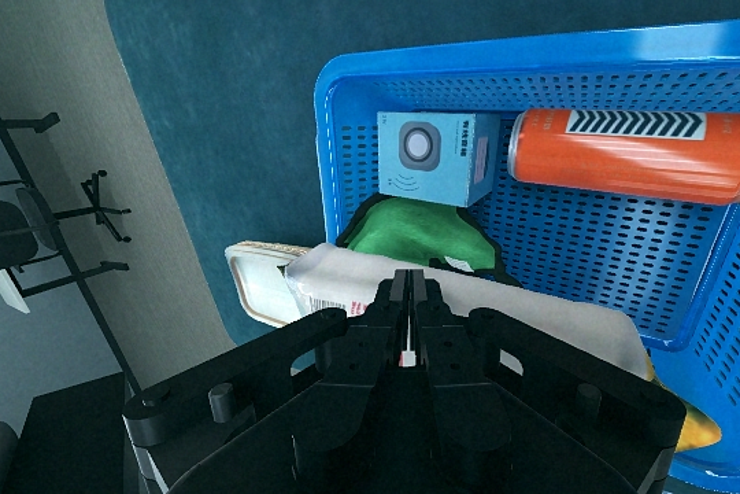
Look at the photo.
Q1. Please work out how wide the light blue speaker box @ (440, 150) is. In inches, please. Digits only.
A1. 3

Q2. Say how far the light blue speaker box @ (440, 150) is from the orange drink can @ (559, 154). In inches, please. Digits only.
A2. 3

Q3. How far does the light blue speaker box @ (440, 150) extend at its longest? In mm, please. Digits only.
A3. 108

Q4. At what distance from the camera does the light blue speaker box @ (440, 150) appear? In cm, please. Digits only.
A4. 25

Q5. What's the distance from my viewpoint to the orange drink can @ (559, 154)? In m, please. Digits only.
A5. 0.23

